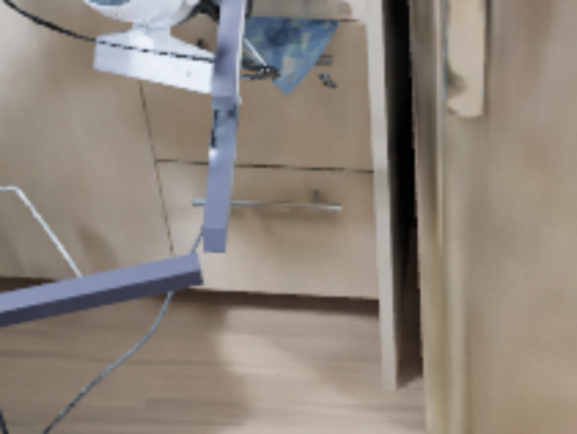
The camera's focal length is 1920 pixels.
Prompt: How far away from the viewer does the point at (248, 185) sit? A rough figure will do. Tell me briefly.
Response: I'd estimate 2.6 m.

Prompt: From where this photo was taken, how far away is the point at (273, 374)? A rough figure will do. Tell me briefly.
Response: Somewhere near 2.8 m.

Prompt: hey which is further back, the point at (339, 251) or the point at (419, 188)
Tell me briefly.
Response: The point at (339, 251) sits farther back.

